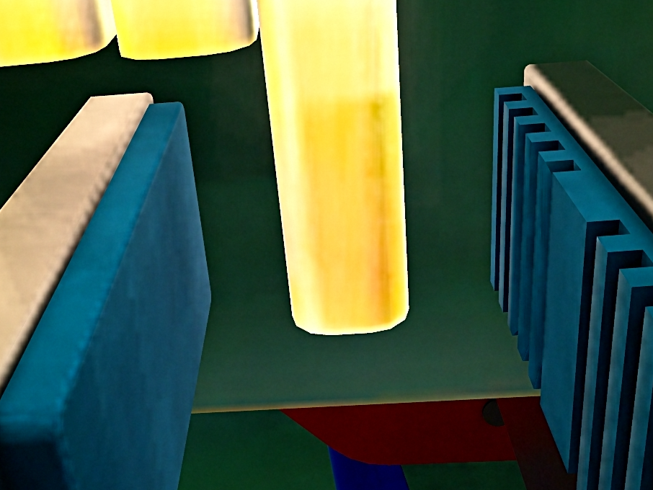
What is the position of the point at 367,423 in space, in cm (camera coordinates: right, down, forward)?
(3.4, 14.8, 72.2)

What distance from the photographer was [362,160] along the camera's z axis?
7.6cm

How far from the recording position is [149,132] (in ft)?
0.23

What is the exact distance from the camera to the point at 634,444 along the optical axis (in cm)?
4.7

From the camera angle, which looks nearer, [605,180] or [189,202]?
[605,180]

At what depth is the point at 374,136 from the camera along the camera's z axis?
7.5 cm

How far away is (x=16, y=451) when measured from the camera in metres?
0.04

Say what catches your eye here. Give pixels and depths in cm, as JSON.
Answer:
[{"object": "long rectangular housing", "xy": [325, 58], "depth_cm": 7.2}]

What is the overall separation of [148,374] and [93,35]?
0.03m

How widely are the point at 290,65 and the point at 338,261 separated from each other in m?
0.02

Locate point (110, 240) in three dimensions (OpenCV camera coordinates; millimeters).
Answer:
(-13, 0, 54)

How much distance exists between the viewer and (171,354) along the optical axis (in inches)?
2.56

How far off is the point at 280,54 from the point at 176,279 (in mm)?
21

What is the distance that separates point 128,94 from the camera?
0.08m

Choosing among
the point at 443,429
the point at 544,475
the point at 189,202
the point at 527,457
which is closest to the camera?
the point at 189,202

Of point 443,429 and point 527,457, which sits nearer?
point 527,457

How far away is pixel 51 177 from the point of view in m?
0.06
